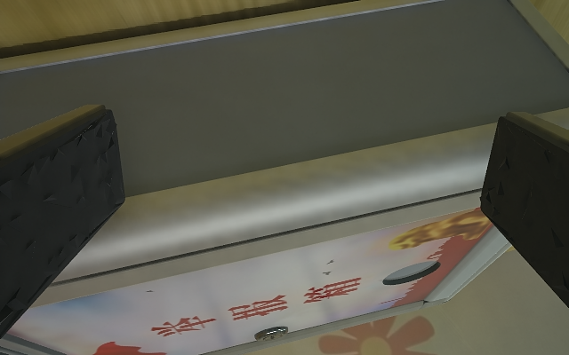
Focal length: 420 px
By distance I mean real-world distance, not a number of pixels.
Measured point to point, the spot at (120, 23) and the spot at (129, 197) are 8.3 centimetres apart.
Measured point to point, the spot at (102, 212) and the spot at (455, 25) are 15.0 centimetres apart.
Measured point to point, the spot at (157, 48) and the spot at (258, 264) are 9.3 centimetres apart.
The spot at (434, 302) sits 28.9 centimetres from the camera.
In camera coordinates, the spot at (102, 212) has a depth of 8.6 centimetres.
